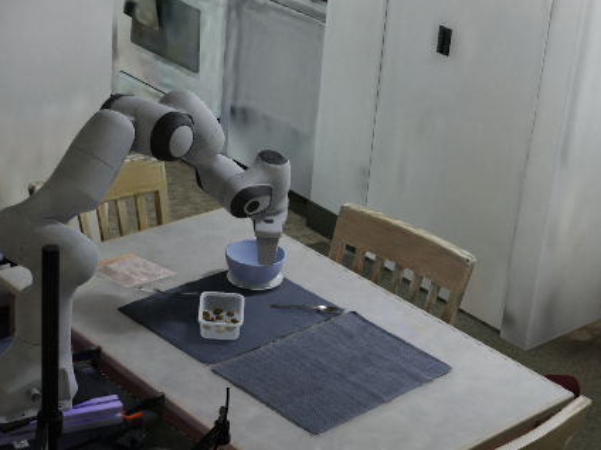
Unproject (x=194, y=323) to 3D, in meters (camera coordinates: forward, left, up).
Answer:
(3.180, 0.246, -0.230)

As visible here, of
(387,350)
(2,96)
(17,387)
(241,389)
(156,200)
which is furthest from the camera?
(2,96)

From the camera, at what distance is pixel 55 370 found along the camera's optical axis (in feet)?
8.09

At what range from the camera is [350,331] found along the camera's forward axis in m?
3.20

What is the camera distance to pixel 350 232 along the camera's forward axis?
356.1 centimetres

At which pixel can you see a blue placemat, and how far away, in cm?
[369,358], 309.4 cm

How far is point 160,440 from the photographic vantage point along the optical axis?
2.78 metres

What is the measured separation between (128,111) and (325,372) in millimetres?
740

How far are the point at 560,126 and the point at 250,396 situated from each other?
1872mm

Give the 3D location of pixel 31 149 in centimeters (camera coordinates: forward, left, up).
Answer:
(430.1, 84.6, 23.9)

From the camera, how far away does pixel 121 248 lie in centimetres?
351.2

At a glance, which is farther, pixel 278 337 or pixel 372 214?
pixel 372 214

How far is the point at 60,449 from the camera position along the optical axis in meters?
2.70

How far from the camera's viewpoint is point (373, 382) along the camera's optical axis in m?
3.00

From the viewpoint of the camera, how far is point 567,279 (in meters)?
4.73

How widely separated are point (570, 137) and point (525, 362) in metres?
0.80

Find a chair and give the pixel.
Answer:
(404, 251)

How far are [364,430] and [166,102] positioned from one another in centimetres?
79.9

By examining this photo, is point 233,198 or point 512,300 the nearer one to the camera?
point 233,198
